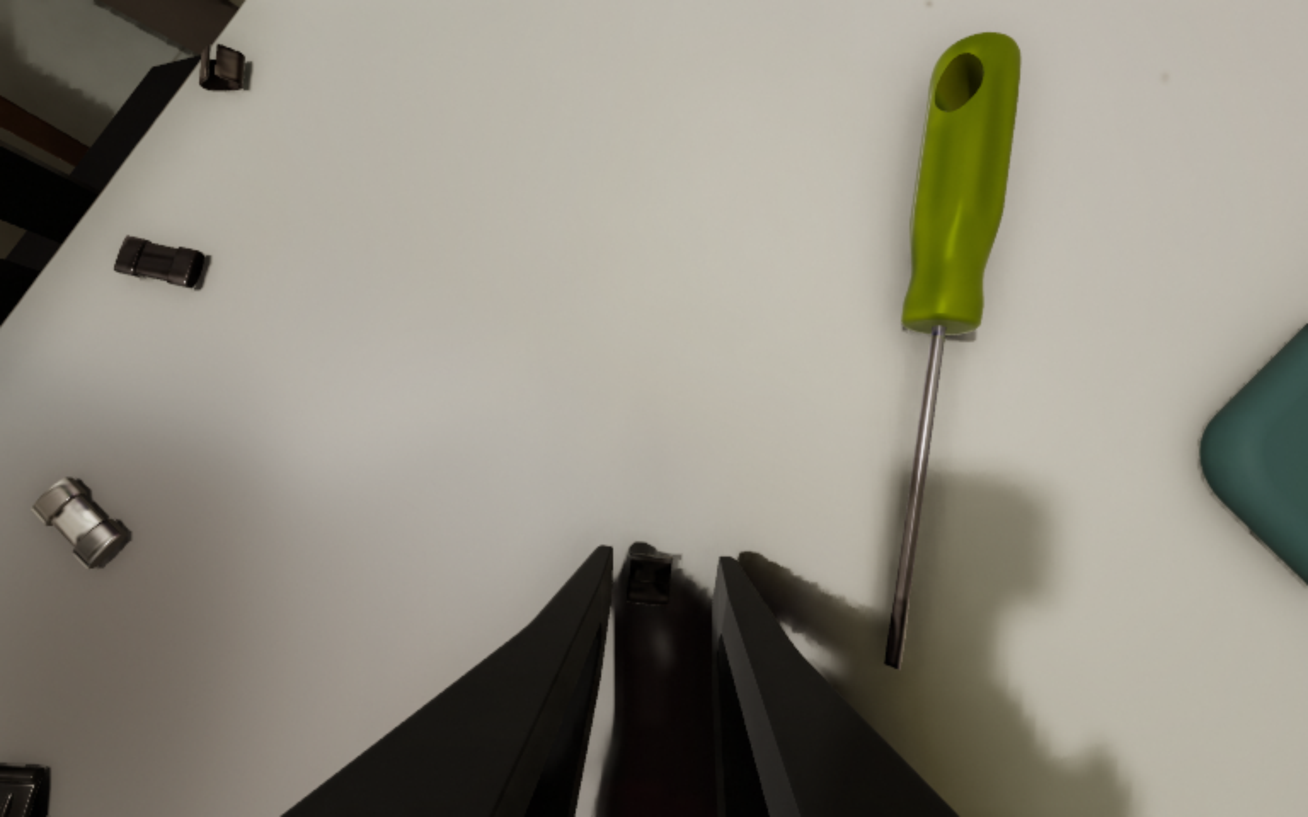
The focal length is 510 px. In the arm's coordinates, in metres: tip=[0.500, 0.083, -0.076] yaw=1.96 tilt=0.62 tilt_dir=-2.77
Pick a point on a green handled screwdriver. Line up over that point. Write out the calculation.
Green handled screwdriver: pixel (961, 102)
Spot straight below the gripper: (663, 565)
Offset right in the image ≈ 0.066 m
Offset up in the image ≈ 0.118 m
Image right, in the arm's axes = (cos(yaw), sin(yaw)) = (cos(1.96), sin(1.96)) = (-0.379, 0.925)
Image up, in the arm's axes = (-sin(yaw), cos(yaw)) = (-0.925, -0.379)
Move = offset right · image right + offset up · image up = 0.066 · (-0.379, 0.925) + 0.118 · (-0.925, -0.379) = (-0.134, 0.016) m
Target = tip + move = (0.500, 0.083) + (-0.134, 0.016) = (0.366, 0.099) m
Length of the move = √((-0.134)² + 0.016²) = 0.135 m
Lined up before the move (within 0.02 m)? 0.135 ≥ 0.02, so no
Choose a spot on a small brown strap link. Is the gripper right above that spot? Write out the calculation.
Small brown strap link: pixel (230, 67)
Spot straight below the gripper: (663, 565)
Offset right in the image ≈ -0.122 m
Offset up in the image ≈ 0.117 m
Image right, in the arm's axes = (cos(yaw), sin(yaw)) = (cos(1.96), sin(1.96)) = (-0.379, 0.925)
Image up, in the arm's axes = (-sin(yaw), cos(yaw)) = (-0.925, -0.379)
Move = offset right · image right + offset up · image up = -0.122 · (-0.379, 0.925) + 0.117 · (-0.925, -0.379) = (-0.062, -0.157) m
Target = tip + move = (0.500, 0.083) + (-0.062, -0.157) = (0.438, -0.074) m
Length of the move = √((-0.062)² + (-0.157)²) = 0.169 m
Lined up (within 0.02 m)? 0.169 ≥ 0.02, so no
